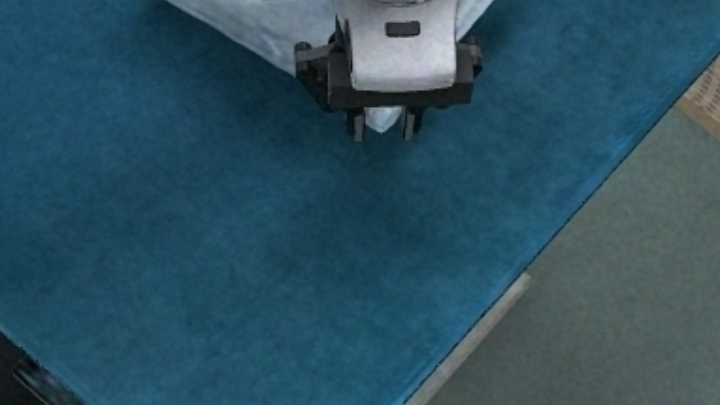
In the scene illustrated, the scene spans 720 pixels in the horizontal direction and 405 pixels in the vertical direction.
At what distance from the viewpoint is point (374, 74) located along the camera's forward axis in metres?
0.815

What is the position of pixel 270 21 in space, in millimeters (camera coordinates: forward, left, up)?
(1042, 69, 140)

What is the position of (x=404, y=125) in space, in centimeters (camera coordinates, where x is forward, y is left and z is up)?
(100.4, -3.3, 5.8)

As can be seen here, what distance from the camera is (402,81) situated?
818 mm

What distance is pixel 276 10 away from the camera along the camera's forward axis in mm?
1046

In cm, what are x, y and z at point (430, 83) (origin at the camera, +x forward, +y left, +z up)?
(82.2, -4.3, 7.3)

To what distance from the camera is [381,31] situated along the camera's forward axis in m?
0.820

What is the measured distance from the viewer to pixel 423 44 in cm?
81.9

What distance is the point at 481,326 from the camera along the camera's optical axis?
179.1 cm

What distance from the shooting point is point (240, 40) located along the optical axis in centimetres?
104.8

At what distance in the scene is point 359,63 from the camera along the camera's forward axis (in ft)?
2.675

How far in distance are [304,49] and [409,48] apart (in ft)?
0.462

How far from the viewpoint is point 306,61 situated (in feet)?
3.070
